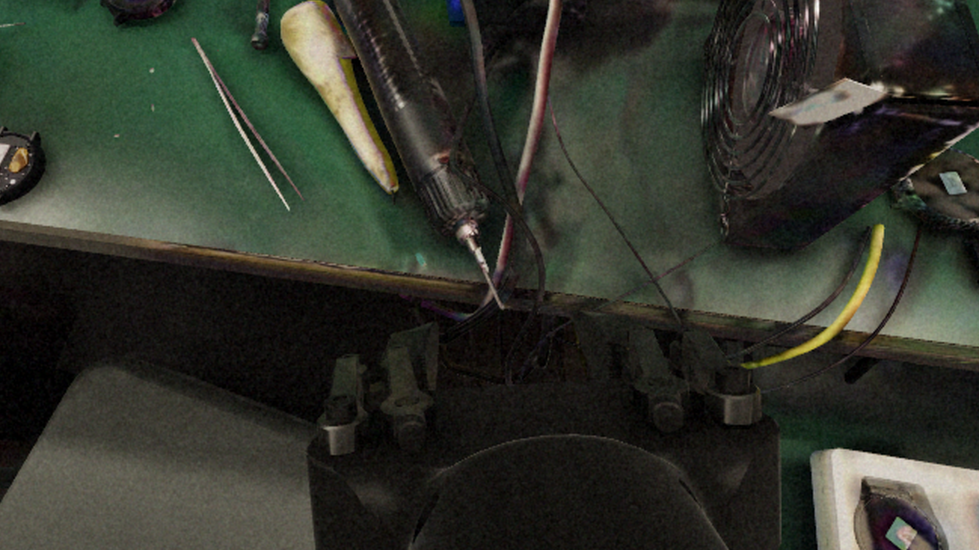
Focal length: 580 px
fingertips → the watch at pixel (x=884, y=516) (centimeters) = 26.3
the white tray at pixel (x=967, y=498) lateral offset from the fingertips (centimeters) = right: 26.0
the black electric screwdriver at pixel (x=400, y=86) offset from fingertips (centimeters) = left: 5.0, up: 10.1 and forward: 8.1
